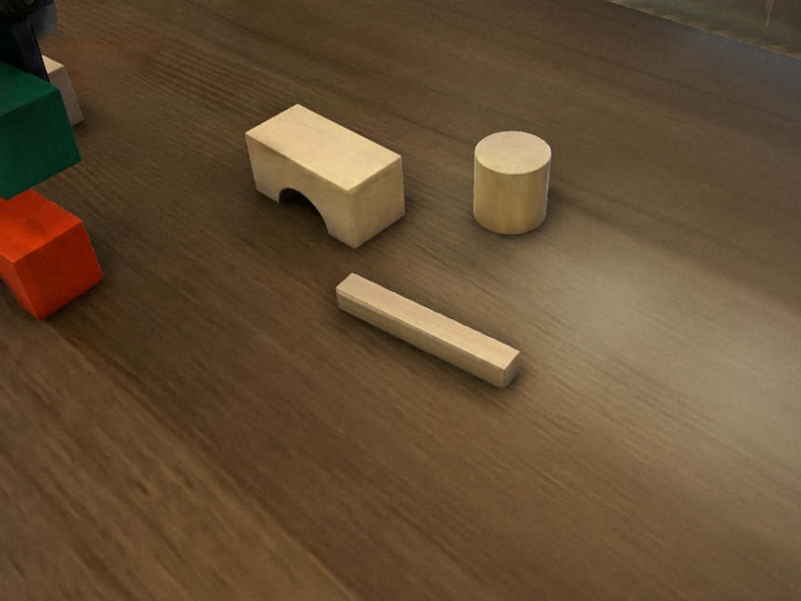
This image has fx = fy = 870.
### Measure the width of the wooden brick at [394, 320] from the image.
13 mm.

### Measure the width of the upright wooden block at [527, 160] from the image.
28 mm.

### Tell me the distance from the camera to the red arch block at [43, 235].
310 mm.

### Between the upright wooden block at [527, 160] and the wooden brick at [394, 320], which object is physically bigger?
The wooden brick.

### the depth at the wooden brick at [394, 320]?
297 mm.

### I'd like to know the distance between the natural wooden arch block at [363, 194] and the wooden brick at [394, 320].
56 mm.

